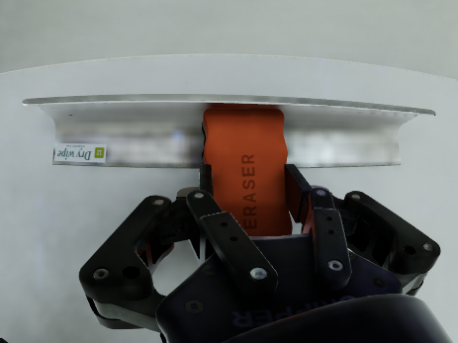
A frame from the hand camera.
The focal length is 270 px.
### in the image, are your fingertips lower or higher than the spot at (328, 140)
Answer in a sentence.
In the image, the fingertips appear lower than the spot at (328, 140).

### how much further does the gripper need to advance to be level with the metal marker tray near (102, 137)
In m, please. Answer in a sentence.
The gripper's remaining advance to be level with the metal marker tray near (102, 137) is 0.03 m.

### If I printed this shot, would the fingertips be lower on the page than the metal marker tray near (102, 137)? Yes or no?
Yes.

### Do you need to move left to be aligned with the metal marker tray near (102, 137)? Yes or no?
yes

